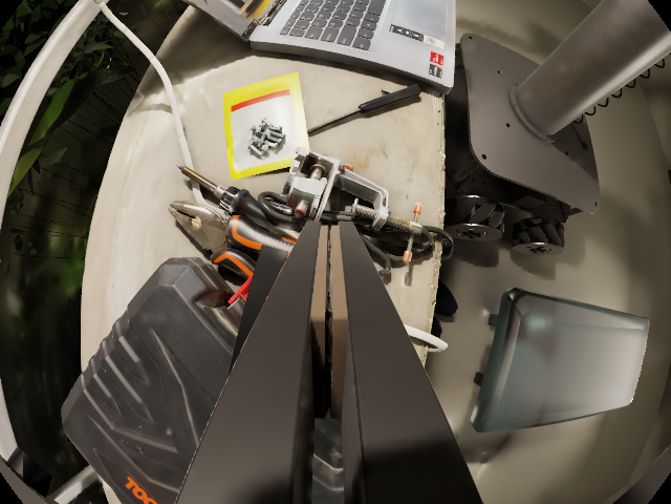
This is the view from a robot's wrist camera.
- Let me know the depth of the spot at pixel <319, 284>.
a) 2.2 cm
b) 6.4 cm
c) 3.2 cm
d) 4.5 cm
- d)
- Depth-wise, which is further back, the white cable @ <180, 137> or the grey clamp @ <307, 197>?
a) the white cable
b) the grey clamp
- a)
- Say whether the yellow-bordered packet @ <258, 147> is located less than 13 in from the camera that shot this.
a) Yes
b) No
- a)
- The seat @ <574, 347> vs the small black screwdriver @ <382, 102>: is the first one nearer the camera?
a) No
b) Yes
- a)
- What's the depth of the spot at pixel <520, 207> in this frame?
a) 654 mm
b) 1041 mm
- a)
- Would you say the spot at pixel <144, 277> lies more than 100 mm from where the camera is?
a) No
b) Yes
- b)
